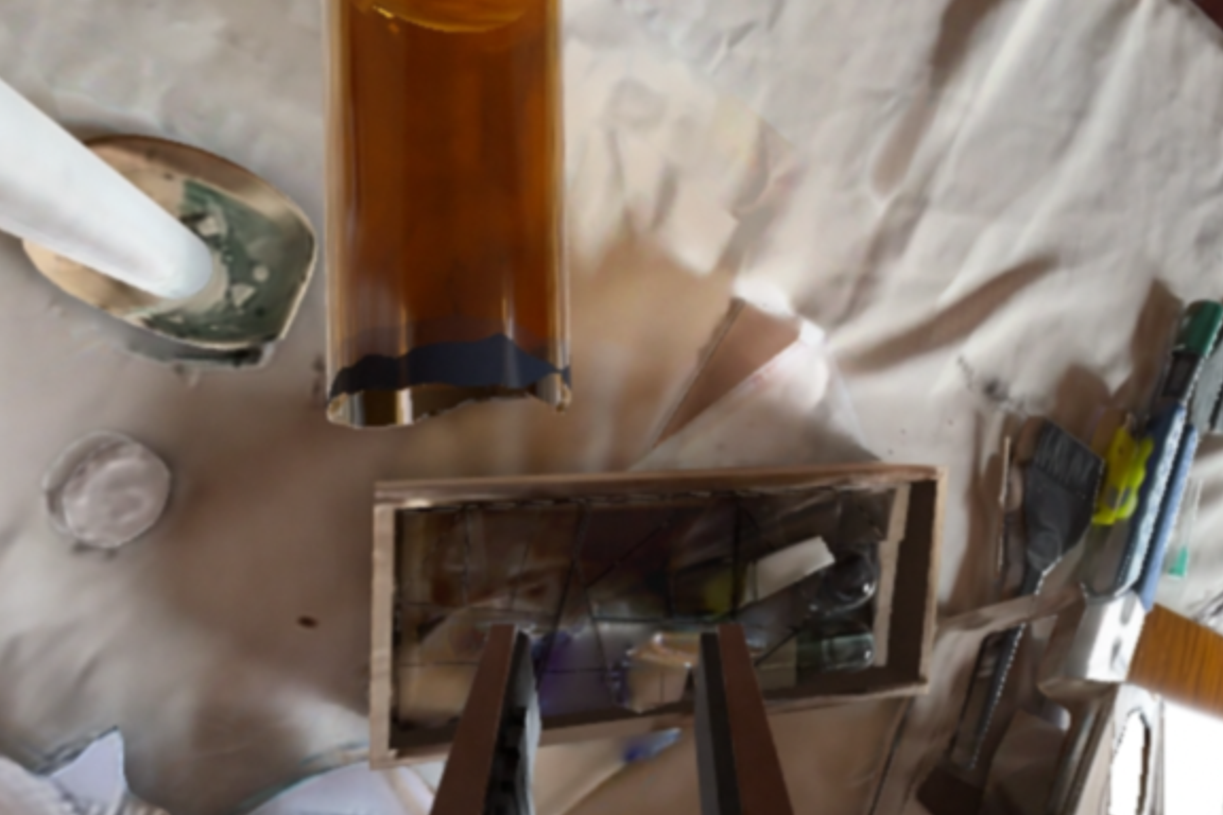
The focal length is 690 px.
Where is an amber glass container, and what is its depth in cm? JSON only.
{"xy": [434, 283], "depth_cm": 18.6}
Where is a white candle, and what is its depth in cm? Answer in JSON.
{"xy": [168, 268], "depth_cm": 19.2}
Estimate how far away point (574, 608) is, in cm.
23.9
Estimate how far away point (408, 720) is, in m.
0.22
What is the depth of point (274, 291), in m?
0.23
